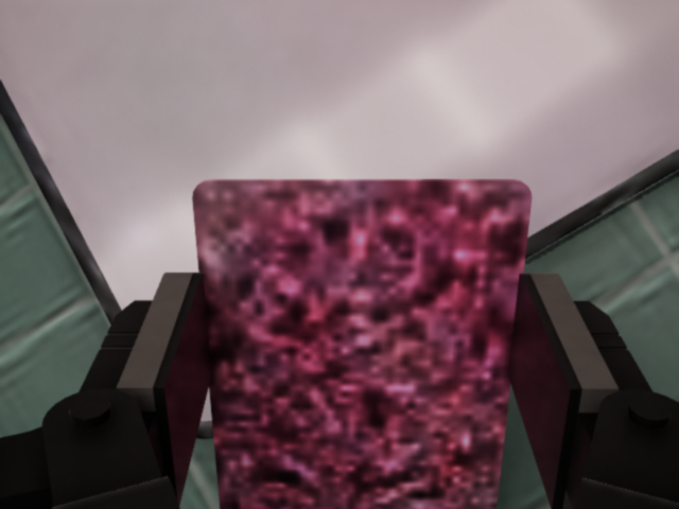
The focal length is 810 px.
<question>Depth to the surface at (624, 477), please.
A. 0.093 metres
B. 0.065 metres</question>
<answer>A</answer>
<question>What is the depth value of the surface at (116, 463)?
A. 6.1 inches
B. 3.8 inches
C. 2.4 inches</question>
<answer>B</answer>
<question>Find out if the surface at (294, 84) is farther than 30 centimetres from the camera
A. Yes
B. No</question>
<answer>B</answer>
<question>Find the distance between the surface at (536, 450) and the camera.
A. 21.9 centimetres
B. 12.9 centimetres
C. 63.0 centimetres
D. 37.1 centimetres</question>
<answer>B</answer>
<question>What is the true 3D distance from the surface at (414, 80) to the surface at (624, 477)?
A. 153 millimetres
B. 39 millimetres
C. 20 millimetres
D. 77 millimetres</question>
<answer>A</answer>
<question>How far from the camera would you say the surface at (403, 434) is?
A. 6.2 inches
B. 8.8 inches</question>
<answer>A</answer>
